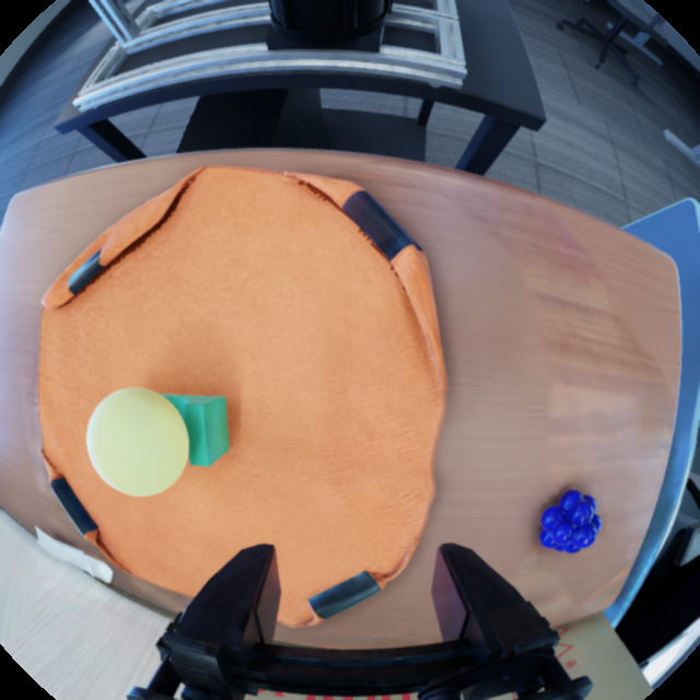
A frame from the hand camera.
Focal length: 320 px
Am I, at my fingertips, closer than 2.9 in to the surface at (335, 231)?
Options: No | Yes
No
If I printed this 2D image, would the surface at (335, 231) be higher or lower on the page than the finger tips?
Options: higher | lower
higher
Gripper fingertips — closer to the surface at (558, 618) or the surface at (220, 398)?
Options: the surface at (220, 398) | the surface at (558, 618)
the surface at (220, 398)
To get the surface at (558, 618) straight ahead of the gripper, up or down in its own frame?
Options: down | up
down
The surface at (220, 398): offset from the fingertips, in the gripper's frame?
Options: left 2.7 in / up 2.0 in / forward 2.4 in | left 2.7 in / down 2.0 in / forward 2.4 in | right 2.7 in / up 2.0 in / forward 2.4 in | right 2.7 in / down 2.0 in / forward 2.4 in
left 2.7 in / up 2.0 in / forward 2.4 in
